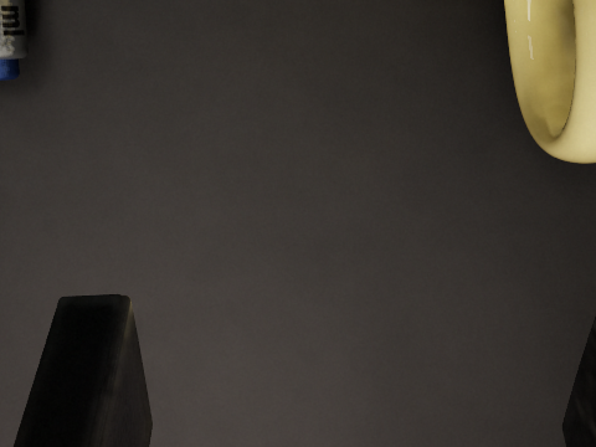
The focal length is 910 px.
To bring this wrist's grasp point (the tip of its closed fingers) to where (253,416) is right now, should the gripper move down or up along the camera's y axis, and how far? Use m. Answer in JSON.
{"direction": "down", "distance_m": 0.039}

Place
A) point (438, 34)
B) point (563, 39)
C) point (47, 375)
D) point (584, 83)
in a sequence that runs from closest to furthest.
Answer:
point (47, 375) < point (584, 83) < point (563, 39) < point (438, 34)

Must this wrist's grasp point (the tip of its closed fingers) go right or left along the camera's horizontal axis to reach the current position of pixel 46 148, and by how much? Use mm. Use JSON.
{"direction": "left", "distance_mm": 70}

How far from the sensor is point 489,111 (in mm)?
230

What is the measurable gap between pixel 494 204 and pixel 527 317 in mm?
32

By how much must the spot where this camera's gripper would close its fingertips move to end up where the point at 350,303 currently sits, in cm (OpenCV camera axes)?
(0.7, 0.8, 14.3)

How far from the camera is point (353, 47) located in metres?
0.23

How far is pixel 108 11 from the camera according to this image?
22.3 cm

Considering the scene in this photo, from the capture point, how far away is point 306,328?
0.792 feet

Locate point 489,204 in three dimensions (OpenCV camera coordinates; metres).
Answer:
(0.050, -0.005, 0.235)

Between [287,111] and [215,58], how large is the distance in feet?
0.07

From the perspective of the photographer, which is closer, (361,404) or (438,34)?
(438,34)

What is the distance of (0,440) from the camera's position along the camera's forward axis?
0.25 metres

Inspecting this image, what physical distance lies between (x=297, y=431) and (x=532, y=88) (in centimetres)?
11.2

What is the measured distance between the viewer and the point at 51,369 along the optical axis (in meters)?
0.08

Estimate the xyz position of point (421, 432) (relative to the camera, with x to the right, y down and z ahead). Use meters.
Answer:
(0.034, 0.057, 0.248)

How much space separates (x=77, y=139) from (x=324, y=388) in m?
0.09

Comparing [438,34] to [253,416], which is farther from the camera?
[253,416]

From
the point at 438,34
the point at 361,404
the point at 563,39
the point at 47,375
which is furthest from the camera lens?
the point at 361,404

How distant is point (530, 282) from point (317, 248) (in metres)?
0.06

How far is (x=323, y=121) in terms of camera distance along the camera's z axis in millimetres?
230

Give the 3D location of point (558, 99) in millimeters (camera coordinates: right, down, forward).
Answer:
(56, -27, 195)

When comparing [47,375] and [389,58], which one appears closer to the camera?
[47,375]

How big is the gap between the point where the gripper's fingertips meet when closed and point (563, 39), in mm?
130

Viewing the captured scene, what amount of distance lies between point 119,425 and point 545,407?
187 millimetres

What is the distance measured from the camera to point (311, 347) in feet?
0.80

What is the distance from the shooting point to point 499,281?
0.787 feet
